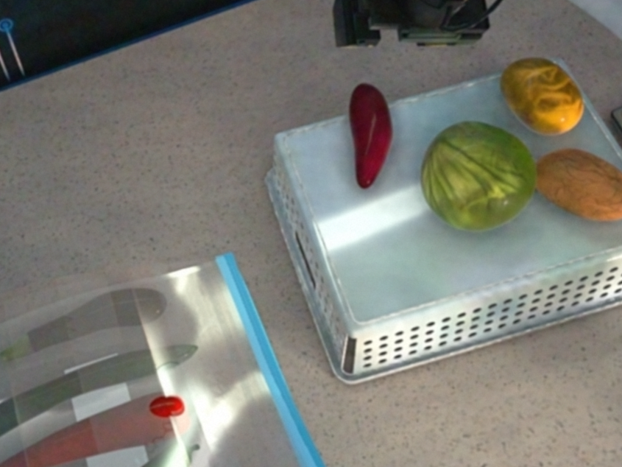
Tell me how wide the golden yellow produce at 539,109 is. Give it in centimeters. 8.4
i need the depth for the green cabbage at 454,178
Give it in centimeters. 83.4
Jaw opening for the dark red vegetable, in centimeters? 3.9
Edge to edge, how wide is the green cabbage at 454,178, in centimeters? 9.8
